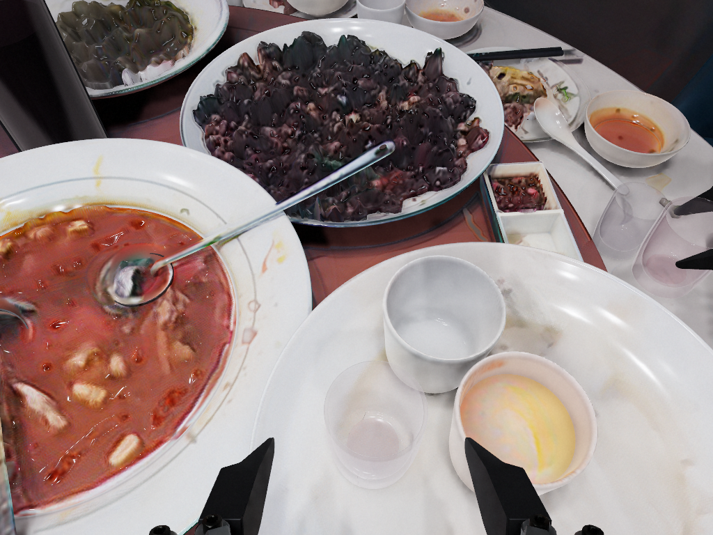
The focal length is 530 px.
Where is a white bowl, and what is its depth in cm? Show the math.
Pixel: (624, 136)
Endpoints: (584, 128), (690, 128)
Size in pixels = 690 − 584 = 106 px
Actual size ≈ 12.3 cm
Depth = focal length × actual size / size in pixels = 530 × 12.3 / 106 = 61.5 cm
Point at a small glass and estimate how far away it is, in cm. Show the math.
Pixel: (372, 402)
Endpoints: (375, 360), (375, 488)
Size in pixels = 488 − 360 = 128 px
Actual size ≈ 7.5 cm
Depth = focal length × actual size / size in pixels = 530 × 7.5 / 128 = 31.1 cm
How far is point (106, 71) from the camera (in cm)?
66.3
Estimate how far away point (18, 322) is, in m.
0.41
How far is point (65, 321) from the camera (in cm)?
41.7
